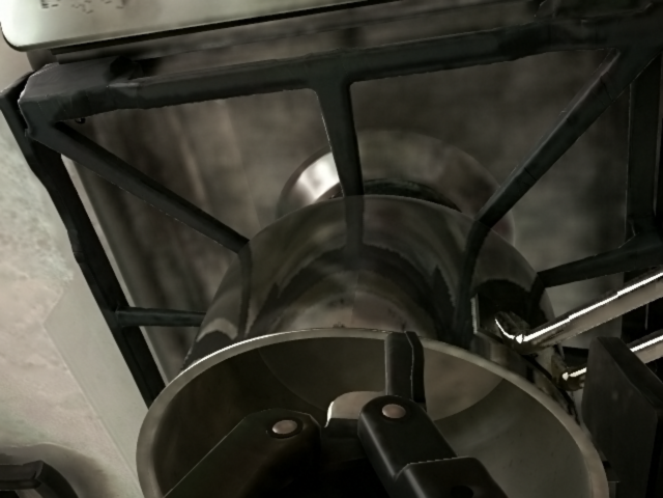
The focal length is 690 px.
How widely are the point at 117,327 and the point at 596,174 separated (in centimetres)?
26.6

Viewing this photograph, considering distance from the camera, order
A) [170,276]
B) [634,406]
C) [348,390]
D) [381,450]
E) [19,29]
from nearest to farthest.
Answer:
1. [381,450]
2. [634,406]
3. [19,29]
4. [348,390]
5. [170,276]

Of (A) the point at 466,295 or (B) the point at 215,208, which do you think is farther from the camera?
(B) the point at 215,208

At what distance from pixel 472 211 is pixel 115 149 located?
18.9 centimetres

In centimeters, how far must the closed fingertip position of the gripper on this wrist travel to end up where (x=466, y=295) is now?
7.4

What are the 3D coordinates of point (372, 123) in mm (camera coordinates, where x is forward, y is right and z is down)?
(363, 21, -65)

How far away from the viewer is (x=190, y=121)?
375 mm

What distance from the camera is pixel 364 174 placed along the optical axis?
37.0 centimetres

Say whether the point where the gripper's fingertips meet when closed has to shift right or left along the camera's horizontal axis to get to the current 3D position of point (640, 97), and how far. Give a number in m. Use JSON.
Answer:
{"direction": "right", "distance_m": 0.089}

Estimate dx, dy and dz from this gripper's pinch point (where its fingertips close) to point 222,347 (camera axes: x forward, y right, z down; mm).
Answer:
(66, -76, 3)

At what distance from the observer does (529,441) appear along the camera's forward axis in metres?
0.324

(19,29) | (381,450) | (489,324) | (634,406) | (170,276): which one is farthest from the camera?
(170,276)

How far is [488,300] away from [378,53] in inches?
4.06

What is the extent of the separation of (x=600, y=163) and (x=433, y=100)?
93 millimetres

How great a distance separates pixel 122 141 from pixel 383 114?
134 mm

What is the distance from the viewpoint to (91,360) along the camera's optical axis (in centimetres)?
45.2

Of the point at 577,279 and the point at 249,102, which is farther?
the point at 249,102

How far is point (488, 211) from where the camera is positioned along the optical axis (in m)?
0.299

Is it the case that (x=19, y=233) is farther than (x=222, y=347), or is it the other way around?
(x=19, y=233)

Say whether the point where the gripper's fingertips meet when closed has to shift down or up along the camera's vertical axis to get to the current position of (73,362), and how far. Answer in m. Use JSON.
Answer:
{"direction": "down", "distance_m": 0.045}

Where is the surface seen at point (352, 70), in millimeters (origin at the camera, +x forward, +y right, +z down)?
(272, 8, -70)

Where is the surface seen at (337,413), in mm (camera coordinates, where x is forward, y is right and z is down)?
(130, 1, 31)

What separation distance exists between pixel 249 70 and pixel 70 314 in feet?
0.754

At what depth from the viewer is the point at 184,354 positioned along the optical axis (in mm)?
426

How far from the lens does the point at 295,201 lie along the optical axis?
392 mm

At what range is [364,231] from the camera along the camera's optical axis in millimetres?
263

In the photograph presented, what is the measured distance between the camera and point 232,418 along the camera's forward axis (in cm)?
34.2
